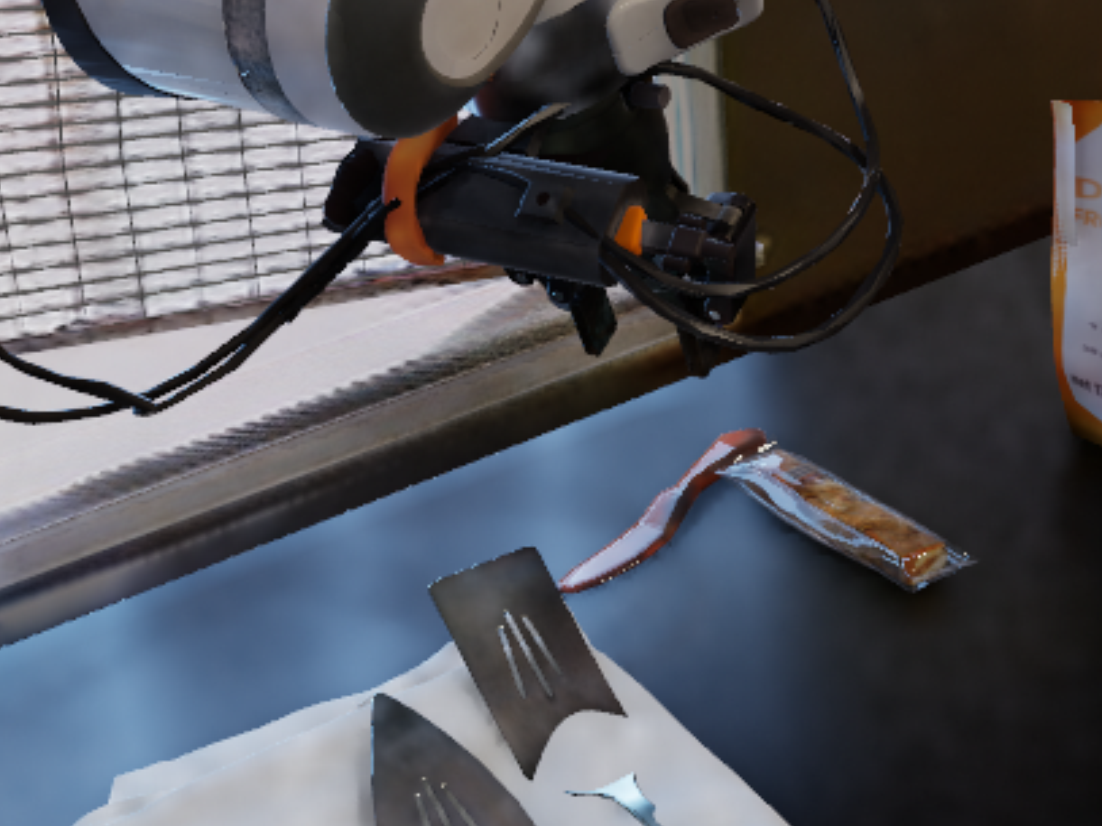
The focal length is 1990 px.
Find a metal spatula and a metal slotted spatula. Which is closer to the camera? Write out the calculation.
Metal spatula: pixel (523, 591), depth ≈ 85.5 cm
Metal slotted spatula: pixel (393, 746), depth ≈ 77.4 cm
Comparison: 77.4 < 85.5
Closer to the camera: metal slotted spatula
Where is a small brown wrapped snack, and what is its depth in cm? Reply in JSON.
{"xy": [881, 542], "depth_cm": 94.8}
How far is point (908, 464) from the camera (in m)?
1.053
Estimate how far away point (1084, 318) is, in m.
1.036
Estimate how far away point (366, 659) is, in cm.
92.1
